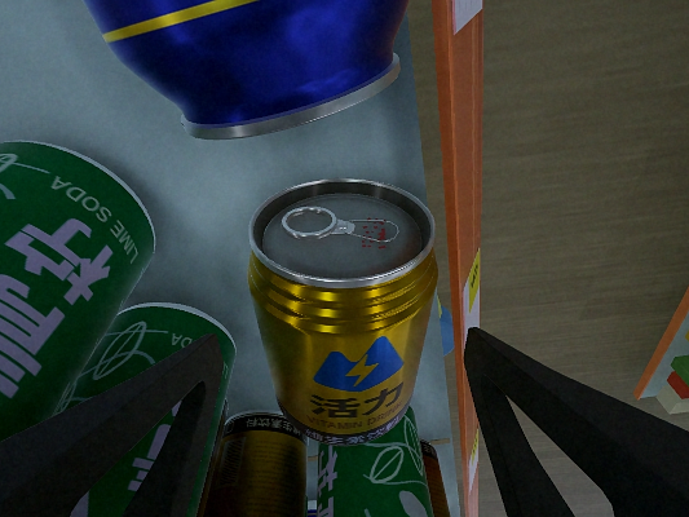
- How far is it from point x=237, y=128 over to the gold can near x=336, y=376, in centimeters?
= 7.8
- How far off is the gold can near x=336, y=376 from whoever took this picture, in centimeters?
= 11.1
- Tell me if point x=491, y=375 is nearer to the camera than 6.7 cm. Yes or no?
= No
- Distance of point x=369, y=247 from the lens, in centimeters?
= 10.7
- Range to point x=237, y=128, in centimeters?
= 6.8
